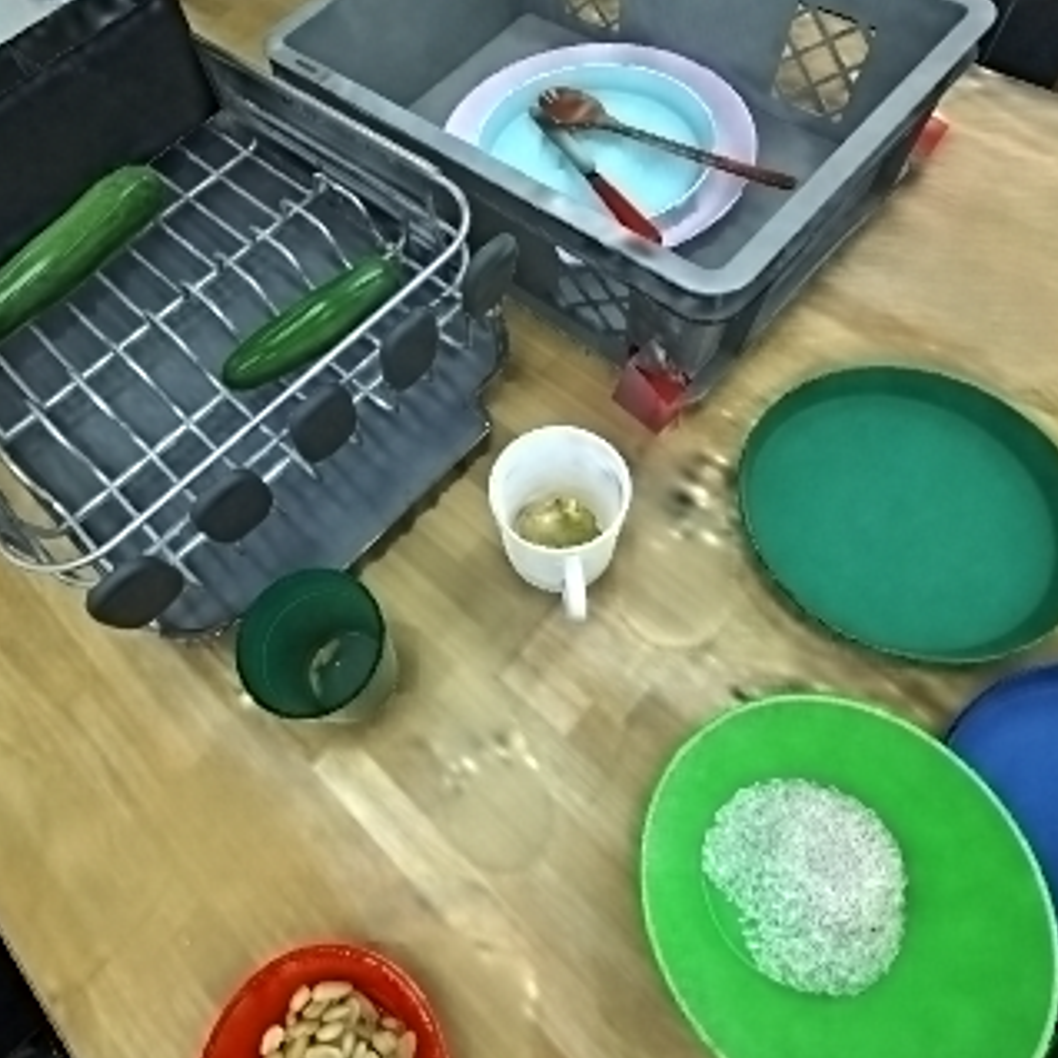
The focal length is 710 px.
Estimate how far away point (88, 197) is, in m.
0.507
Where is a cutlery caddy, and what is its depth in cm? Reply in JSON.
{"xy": [21, 174], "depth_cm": 49.8}
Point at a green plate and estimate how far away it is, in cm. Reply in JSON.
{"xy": [889, 517], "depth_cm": 42.2}
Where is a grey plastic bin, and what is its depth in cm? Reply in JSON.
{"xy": [404, 81], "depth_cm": 61.7}
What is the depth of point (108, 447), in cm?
48.4
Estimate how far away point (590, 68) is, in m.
0.596
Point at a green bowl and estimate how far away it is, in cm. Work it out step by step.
Location: (979, 1046)
Endpoints: (715, 1056), (986, 785)
Size in pixels = sqrt((986 - 715)**2 + (1056 - 785)**2) = 383 px
Real size ~ 15.8 cm
Distance = focal length * real size / size in pixels = 710 * 15.8 / 383 = 29.3 cm
